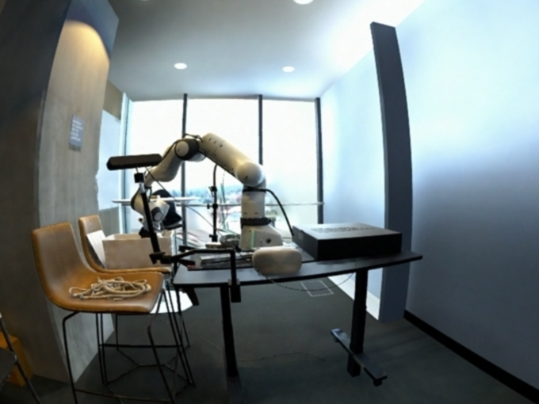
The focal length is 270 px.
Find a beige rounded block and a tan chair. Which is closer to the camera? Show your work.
Beige rounded block: pixel (277, 261), depth: about 96.0 cm
Tan chair: pixel (61, 272), depth: about 85.6 cm
Depths: 85.6 < 96.0
Answer: tan chair
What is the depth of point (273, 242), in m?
1.19
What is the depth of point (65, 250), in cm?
92.9
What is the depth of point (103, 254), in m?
1.23
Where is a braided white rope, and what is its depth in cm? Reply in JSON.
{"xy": [122, 283], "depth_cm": 99.2}
